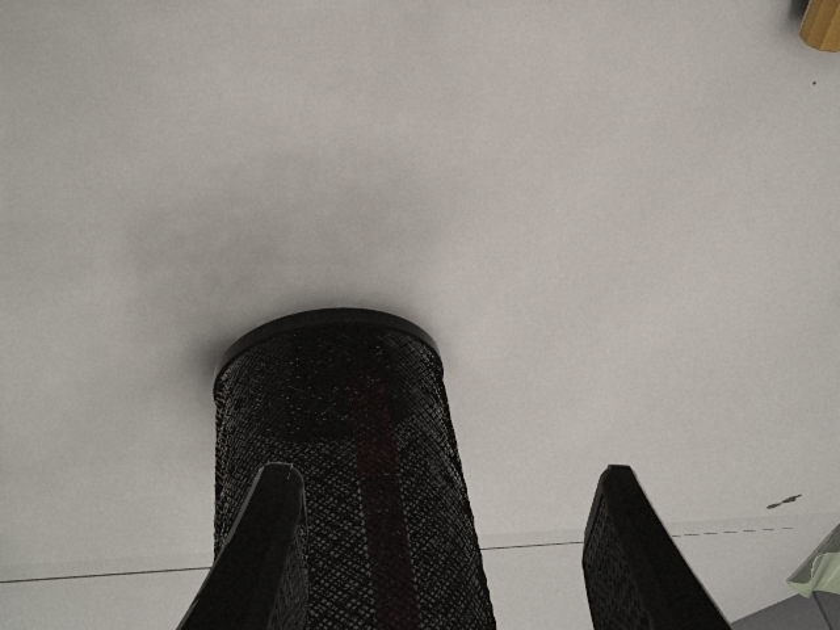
Based on this wrist cam shot, is the surface at <494, 168> left of where the TCP is now? Yes or no? No.
How far past the fingertips, in the pointing direction, is the surface at <662, 373>? 13.8 centimetres.
how far left or right do the fingers have to go to be in line with the surface at <662, 373> 9.9 centimetres right.
For alignment with the surface at <557, 281>, is a left correction of the hand required? Yes or no? No.
How far must I push the gripper forward so the fingertips line up with the surface at <557, 281>? 11.3 centimetres.
